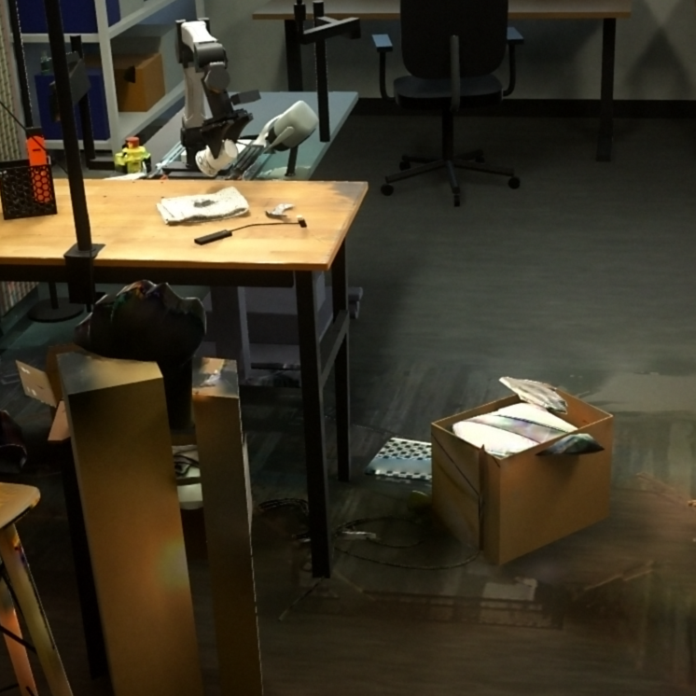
The depth at the emergency stop button located at 121,160 is 404 cm.
Along the camera's viewing axis, the white cloth located at 174,209 is 346 cm out.
distance from the emergency stop button located at 121,160 to the white paper cup located at 211,164 is roughly 59 cm
Of the white paper cup located at 211,164 and the surface at 67,398, the one in front from the camera's view is the surface at 67,398.
The additional distance from the camera to the surface at 78,120, beyond the black pen holder located at 19,182, is 186 cm.
From where the picture was taken, the surface at 12,454 is about 399 cm away.
